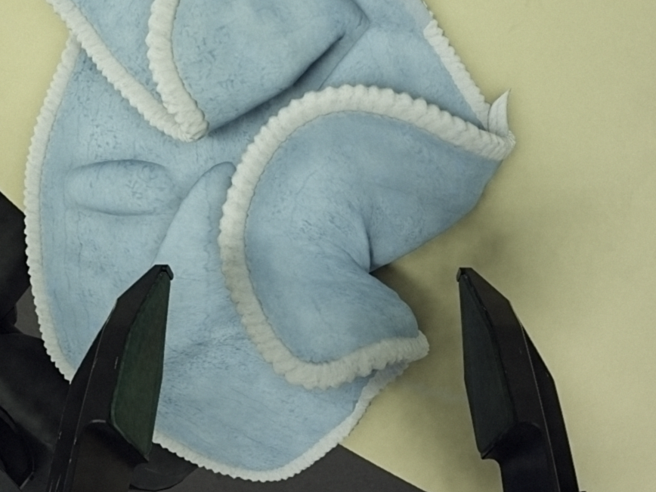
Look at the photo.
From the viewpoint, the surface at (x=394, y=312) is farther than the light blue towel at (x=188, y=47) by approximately 2.7 cm.
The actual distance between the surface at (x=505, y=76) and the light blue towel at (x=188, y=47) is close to 13.3 cm.
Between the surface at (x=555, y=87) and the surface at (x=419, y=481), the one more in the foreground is the surface at (x=555, y=87).
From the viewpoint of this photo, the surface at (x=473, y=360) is 12.3 cm away.
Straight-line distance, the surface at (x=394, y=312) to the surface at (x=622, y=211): 12.8 cm.
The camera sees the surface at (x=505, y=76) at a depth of 19.5 cm.
